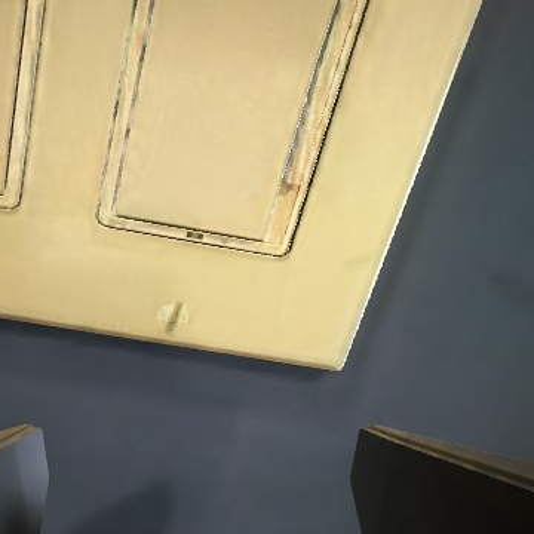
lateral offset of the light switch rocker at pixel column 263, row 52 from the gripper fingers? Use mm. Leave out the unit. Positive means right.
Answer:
9
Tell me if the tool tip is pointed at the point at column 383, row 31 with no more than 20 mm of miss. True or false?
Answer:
False
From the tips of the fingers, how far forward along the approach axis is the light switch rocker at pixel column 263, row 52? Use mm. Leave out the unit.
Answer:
35
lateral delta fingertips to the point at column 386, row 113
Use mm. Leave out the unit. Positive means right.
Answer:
29
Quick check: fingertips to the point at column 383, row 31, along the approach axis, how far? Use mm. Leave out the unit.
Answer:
38
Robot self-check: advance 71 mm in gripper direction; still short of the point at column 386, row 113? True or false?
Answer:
False
